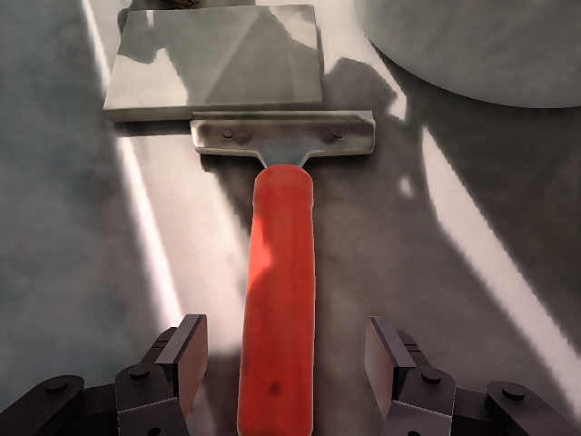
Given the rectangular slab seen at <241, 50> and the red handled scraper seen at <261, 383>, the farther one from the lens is the rectangular slab.
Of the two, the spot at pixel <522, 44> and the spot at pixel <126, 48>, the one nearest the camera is the spot at pixel <522, 44>.
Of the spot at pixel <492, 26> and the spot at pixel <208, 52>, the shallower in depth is the spot at pixel <492, 26>.
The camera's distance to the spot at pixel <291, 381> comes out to 148 mm.
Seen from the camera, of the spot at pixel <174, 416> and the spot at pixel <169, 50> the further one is the spot at pixel <169, 50>.
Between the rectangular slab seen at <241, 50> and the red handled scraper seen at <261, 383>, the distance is 196 mm.
